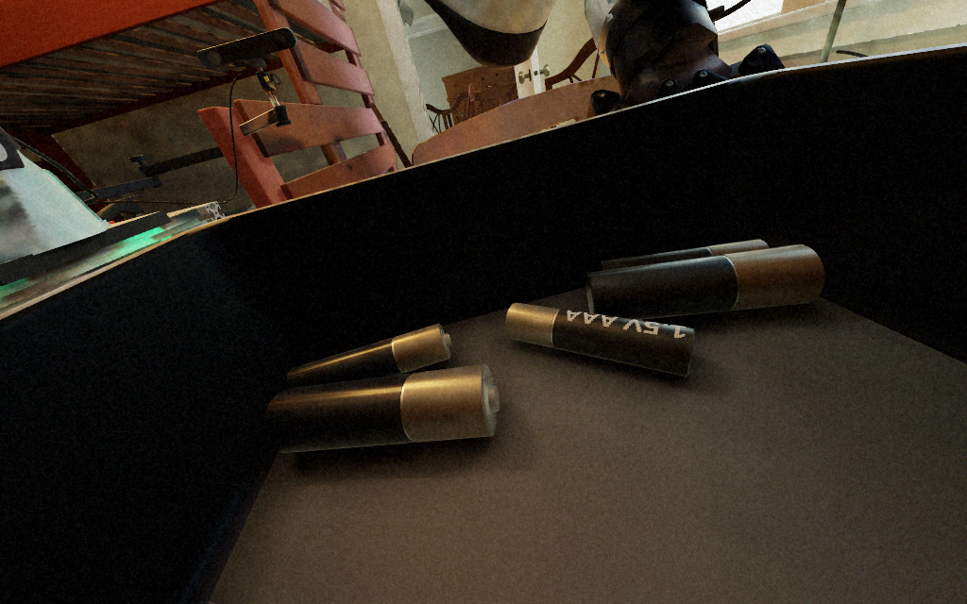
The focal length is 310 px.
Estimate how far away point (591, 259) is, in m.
0.102
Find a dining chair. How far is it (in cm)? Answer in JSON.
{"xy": [568, 70], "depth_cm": 122.4}
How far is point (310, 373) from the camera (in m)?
0.080
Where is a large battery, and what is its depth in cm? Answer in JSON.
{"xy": [330, 406], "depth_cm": 6.3}
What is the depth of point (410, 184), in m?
0.087
